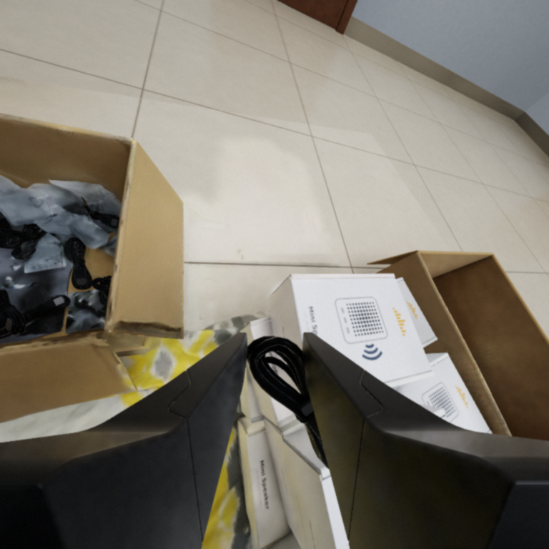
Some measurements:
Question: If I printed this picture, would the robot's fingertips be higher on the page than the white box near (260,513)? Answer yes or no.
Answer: Yes.

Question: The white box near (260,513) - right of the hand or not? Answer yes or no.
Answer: no

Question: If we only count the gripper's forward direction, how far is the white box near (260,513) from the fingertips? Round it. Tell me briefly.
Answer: Roughly 10 centimetres.

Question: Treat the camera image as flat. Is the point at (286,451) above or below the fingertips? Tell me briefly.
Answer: In the camera image, the point at (286,451) is below the fingertips.

